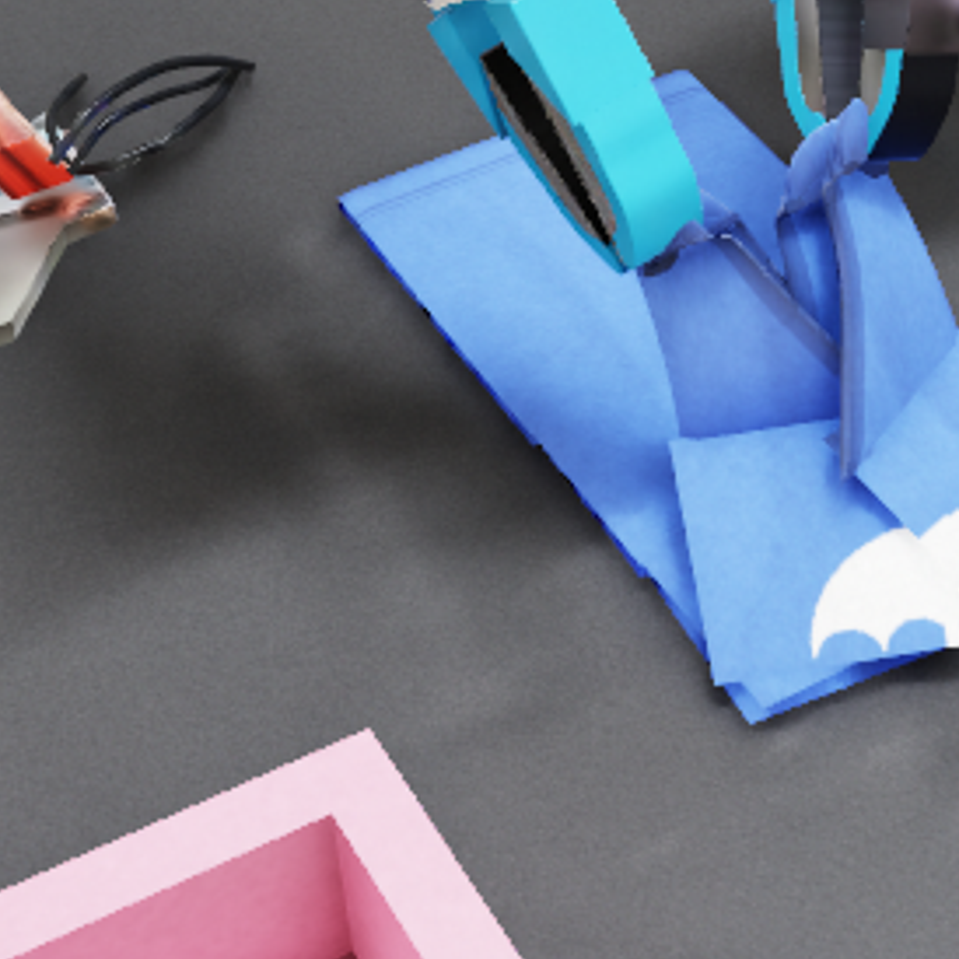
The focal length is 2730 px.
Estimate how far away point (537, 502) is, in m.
0.93
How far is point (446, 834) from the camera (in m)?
0.82
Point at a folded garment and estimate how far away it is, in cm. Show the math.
Position in the image: (880, 467)
Opposite edges: (580, 496), (922, 241)
Size in pixels = √((922 − 580)² + (496 − 241)²) = 427 px
True size ≈ 14.3 cm
Depth = focal length × true size / size in pixels = 2730 × 14.3 / 427 = 91.4 cm
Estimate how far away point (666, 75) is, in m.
1.09
